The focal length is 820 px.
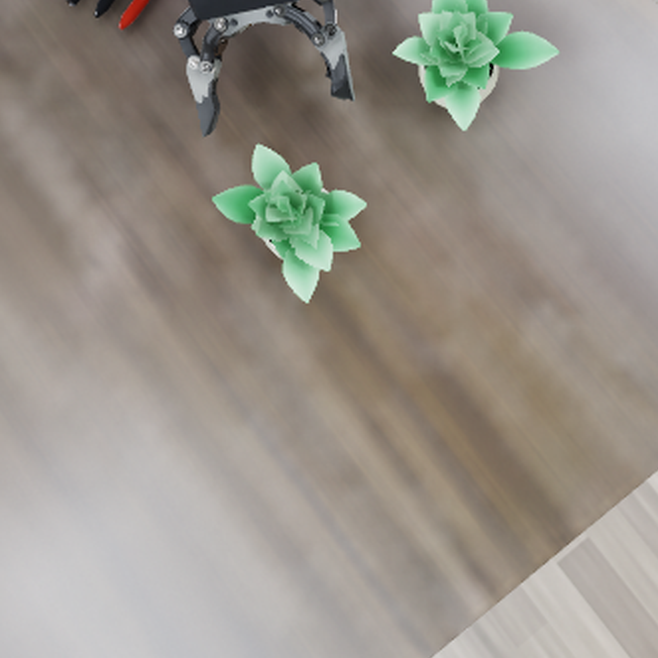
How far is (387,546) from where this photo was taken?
636 mm

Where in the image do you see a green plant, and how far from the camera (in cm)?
(304,215), 57.8 cm

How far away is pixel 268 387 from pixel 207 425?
0.055m

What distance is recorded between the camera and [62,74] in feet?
2.279

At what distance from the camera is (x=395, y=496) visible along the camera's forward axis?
0.637 meters

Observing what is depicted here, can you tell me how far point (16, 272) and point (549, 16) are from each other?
48.0cm

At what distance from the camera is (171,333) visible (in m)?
0.669

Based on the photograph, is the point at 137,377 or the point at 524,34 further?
the point at 137,377

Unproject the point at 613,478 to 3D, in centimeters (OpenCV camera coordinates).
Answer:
(21.4, 11.1, 61.4)

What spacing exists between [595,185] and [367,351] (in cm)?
22.3

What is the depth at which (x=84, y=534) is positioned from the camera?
670 mm

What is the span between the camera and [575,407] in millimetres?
620

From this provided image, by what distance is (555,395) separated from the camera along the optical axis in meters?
0.623

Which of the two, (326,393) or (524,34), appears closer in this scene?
(524,34)

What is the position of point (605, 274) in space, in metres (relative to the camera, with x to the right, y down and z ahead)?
(0.216, -0.042, 0.621)

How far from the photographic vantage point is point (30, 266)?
689 mm

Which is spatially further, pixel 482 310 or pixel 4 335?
pixel 4 335

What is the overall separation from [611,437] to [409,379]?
0.520 ft
